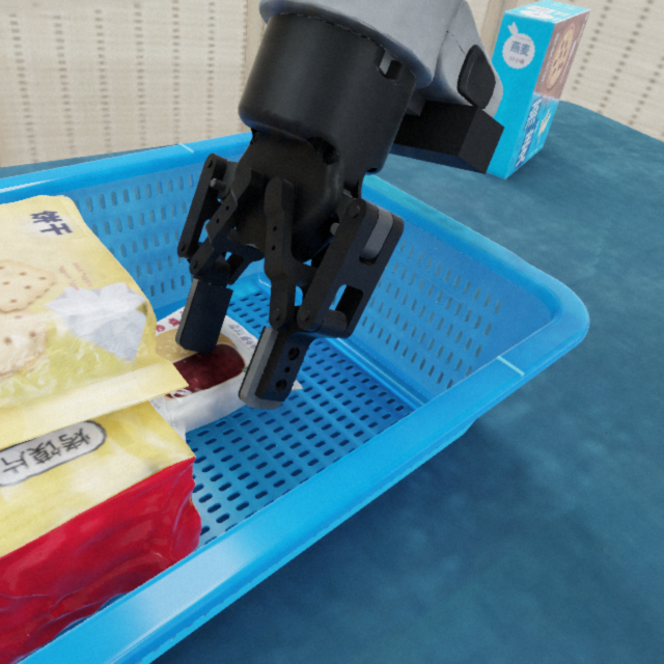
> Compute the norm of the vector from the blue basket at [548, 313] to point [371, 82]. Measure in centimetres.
14.6
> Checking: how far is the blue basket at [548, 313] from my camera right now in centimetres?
32.7
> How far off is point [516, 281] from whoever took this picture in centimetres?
34.3
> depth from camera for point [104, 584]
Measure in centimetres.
25.6
